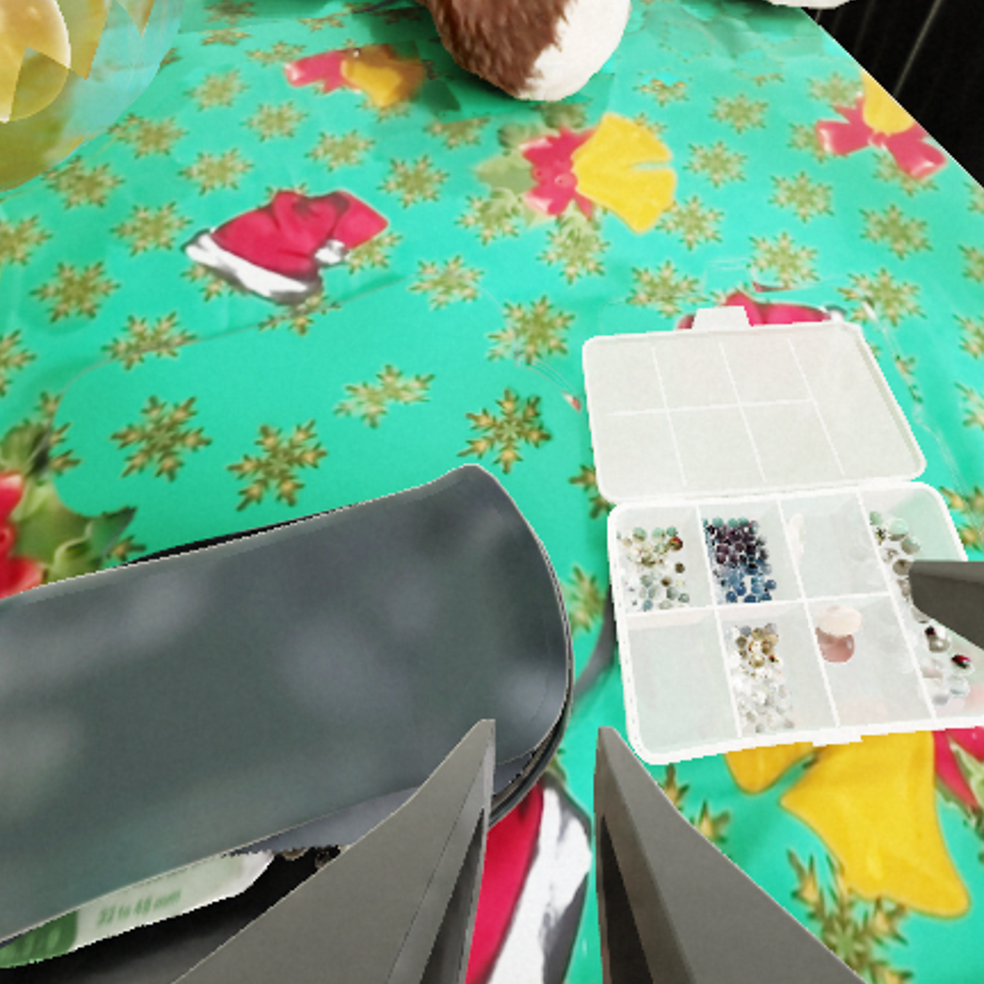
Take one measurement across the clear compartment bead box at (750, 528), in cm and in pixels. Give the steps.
Actual span ~ 13.8 cm
Edges: (607, 546), (944, 505)
Apparent span = sqrt((944 - 607)**2 + (546 - 505)**2) = 339 px
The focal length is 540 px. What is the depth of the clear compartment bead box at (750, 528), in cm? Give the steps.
Distance = focal length * actual span / apparent span = 540 * 13.8 / 339 = 22.0 cm
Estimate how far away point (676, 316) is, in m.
0.29
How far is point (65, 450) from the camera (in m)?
0.25
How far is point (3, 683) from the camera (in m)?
0.16
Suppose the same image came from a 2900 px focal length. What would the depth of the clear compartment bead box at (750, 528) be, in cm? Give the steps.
Distance = focal length * actual span / apparent span = 2900 * 13.8 / 339 = 118.1 cm
